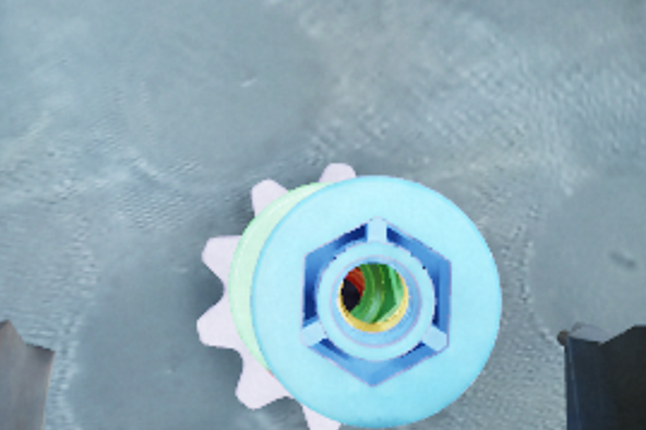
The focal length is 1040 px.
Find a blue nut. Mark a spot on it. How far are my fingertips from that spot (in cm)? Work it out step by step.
Where the fingertips would meet: at (310, 372), depth ≈ 12.7 cm
Blue nut: at (426, 243), depth ≈ 14.3 cm
Ahead = object depth − fingertip depth = 14.3 − 12.7 = 1.6 cm
Right of the fingertips ≈ 1.6 cm
Down from the fingertips ≈ -1.5 cm
Distance = √(ahead² + right² + down²) = √(1.6² + 1.6² + (-1.5)²) = 2.7 cm
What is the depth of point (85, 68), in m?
0.219
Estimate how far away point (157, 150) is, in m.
0.218
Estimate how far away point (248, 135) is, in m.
0.218
